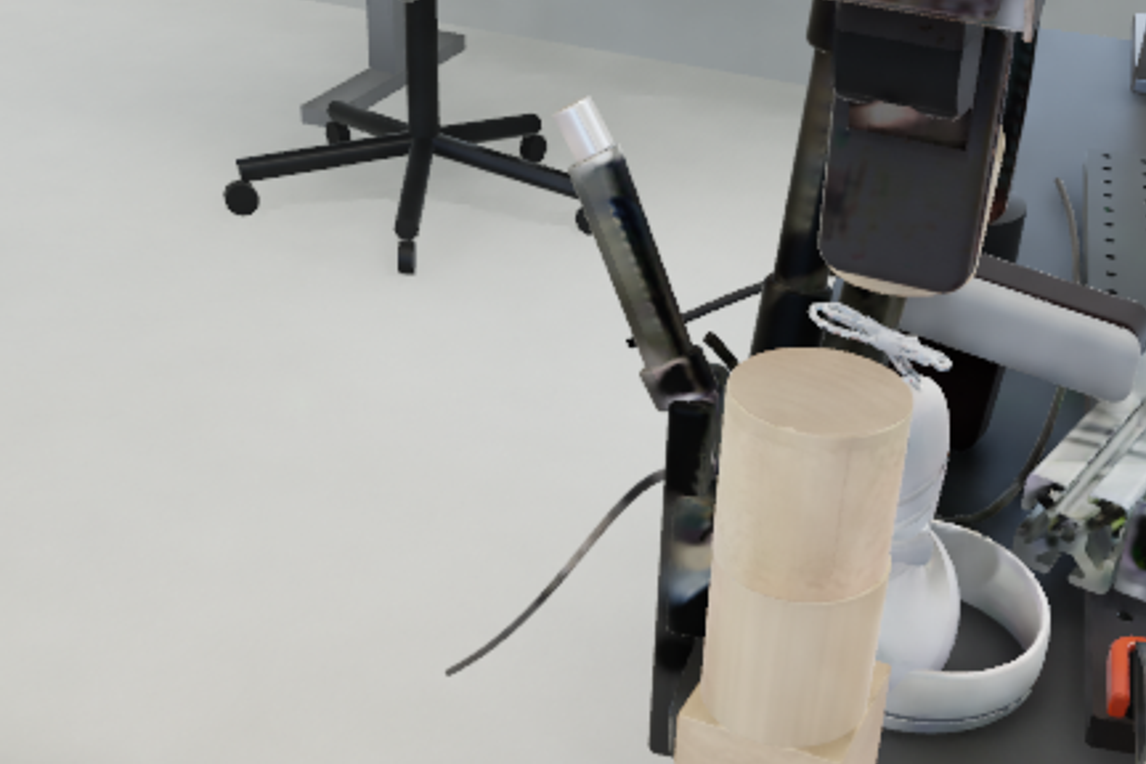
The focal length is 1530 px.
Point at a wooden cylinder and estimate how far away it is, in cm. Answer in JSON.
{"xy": [797, 476], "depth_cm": 22.2}
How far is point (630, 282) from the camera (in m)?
0.484
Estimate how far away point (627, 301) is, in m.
0.488
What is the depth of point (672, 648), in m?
0.553
